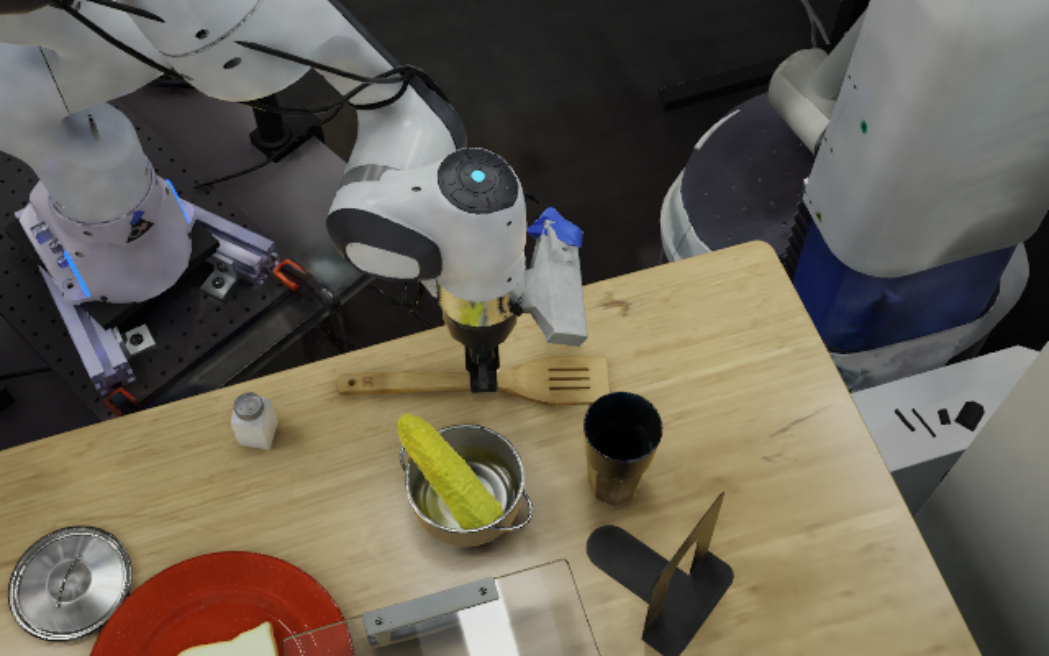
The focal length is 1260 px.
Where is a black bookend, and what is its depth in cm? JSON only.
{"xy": [646, 578], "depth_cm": 127.9}
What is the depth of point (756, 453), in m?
1.359
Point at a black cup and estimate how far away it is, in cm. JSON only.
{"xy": [612, 435], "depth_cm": 130.2}
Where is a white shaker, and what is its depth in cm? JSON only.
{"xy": [259, 433], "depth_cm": 132.1}
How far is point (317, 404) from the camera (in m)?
1.382
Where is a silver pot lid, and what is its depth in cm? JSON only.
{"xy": [79, 594], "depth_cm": 126.0}
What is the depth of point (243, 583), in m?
1.258
